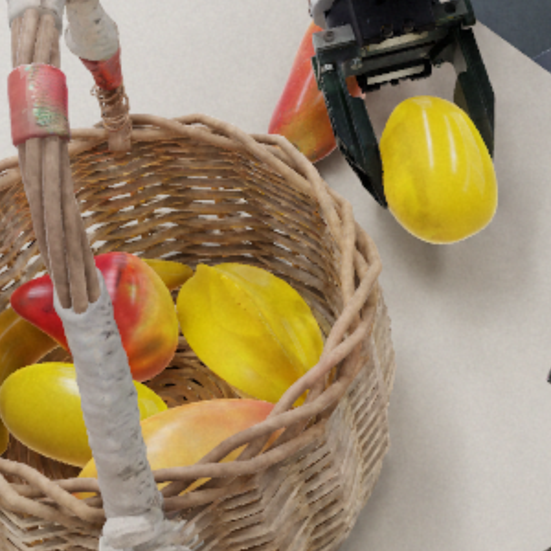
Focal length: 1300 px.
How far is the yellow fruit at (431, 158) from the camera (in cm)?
61.1
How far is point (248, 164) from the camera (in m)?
0.572
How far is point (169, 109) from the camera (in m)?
0.728
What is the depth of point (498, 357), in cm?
59.8
